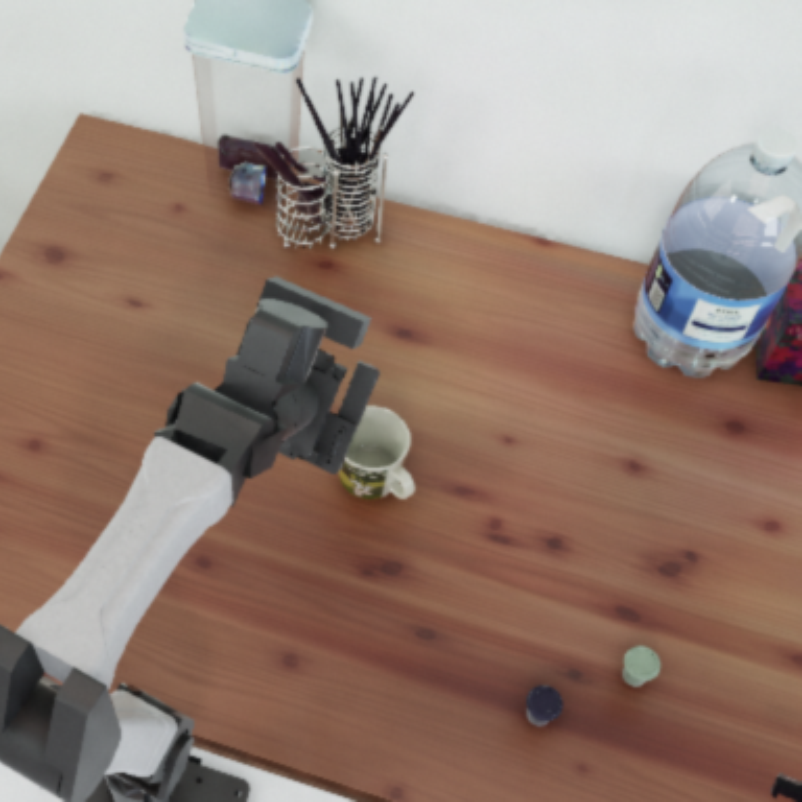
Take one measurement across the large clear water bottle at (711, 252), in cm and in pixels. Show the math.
Physical size ≈ 14.3 cm
Edges: (664, 229), (785, 290)
Apparent size = √((785 − 664)² + (290 − 229)²) = 136 px
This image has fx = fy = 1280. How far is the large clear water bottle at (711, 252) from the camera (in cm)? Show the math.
Distance from the camera = focal length × physical size ÷ apparent size = 1280 × 14.3 ÷ 136 = 134.6 cm
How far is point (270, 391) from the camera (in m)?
0.99
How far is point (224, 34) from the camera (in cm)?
143.0
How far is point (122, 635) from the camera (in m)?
0.89
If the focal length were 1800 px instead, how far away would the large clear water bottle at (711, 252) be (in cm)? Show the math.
Distance from the camera = focal length × physical size ÷ apparent size = 1800 × 14.3 ÷ 136 = 189.3 cm
